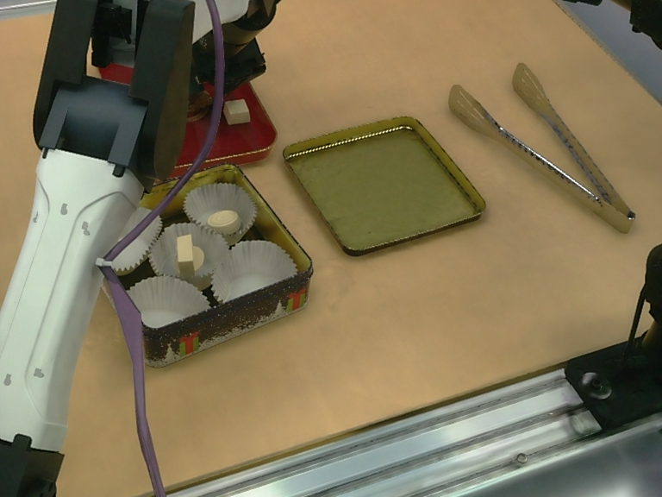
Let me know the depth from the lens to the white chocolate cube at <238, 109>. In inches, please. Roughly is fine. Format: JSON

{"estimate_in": 43}

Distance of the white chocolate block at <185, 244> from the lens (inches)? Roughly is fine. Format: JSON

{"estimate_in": 35}

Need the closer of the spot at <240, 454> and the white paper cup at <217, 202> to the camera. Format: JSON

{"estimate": "spot at <240, 454>"}

